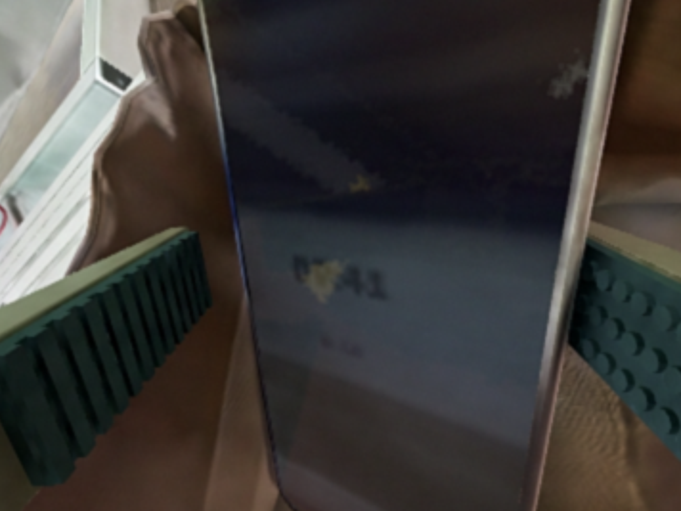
the surface at (406, 73) depth value - 2.5 inches
the surface at (444, 100) depth value - 2.5 inches
the surface at (56, 199) depth value - 12.2 inches
the surface at (651, 481) depth value - 3.9 inches
the surface at (651, 6) depth value - 2.7 inches
the surface at (352, 230) depth value - 3.1 inches
